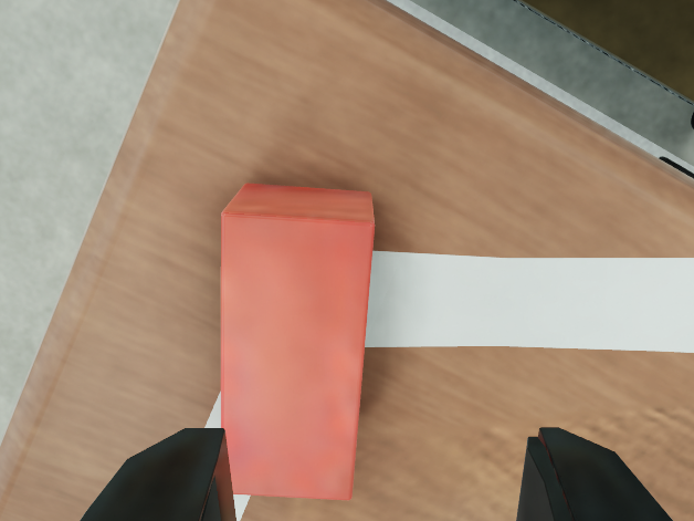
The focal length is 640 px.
camera depth of point (x=176, y=266) (metres) ... 0.148
camera depth of point (x=421, y=215) (metres) ... 0.144
camera depth of point (x=587, y=454) (metres) ... 0.079
camera depth of point (x=681, y=508) (metres) ... 0.167
camera depth of point (x=284, y=391) (metres) ... 0.127
camera depth of point (x=91, y=208) (metres) ... 0.826
depth at point (x=51, y=186) (metres) ... 0.818
